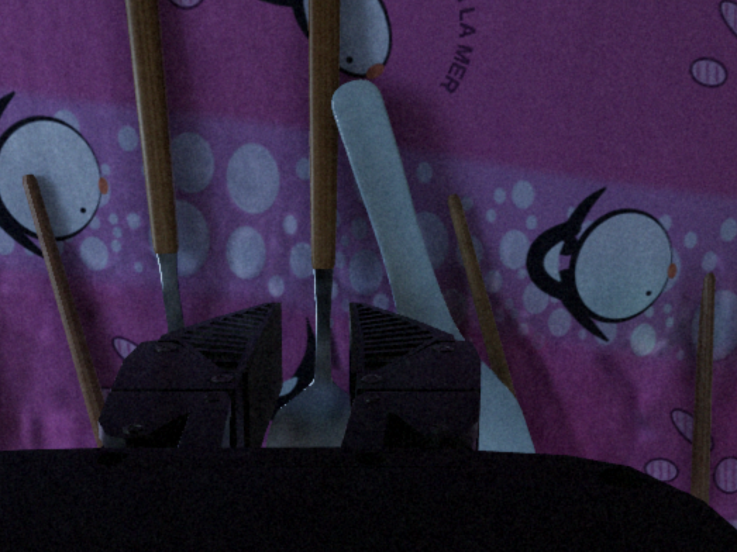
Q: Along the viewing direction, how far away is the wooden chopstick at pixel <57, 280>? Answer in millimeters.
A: Roughly 212 millimeters
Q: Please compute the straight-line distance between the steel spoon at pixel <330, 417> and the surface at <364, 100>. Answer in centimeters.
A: Roughly 11.1 centimeters
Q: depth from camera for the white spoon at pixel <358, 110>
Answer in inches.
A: Roughly 8.0 inches
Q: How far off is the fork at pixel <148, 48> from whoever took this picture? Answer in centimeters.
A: Roughly 19.9 centimeters
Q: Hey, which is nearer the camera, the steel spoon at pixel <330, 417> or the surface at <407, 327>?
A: The surface at <407, 327>
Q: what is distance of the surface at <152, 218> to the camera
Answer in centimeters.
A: Roughly 20.7 centimeters
